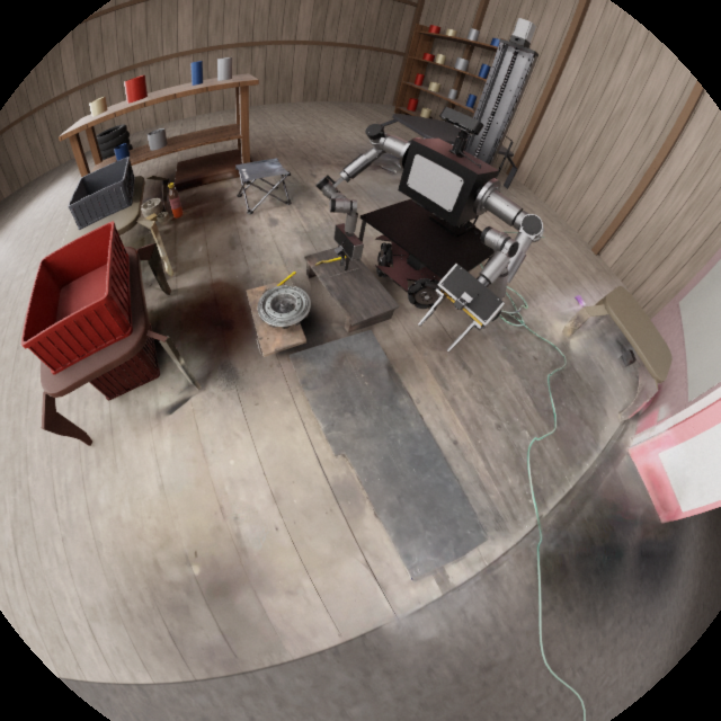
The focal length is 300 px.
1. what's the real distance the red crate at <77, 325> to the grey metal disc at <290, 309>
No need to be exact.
About 31 inches apart.
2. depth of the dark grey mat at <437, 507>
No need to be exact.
Around 37 inches.
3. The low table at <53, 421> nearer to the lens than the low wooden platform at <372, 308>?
yes
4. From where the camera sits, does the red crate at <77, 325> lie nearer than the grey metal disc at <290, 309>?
yes
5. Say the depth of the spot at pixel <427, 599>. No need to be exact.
31 inches or so.
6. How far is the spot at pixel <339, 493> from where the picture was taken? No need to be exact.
The depth is 37 inches.
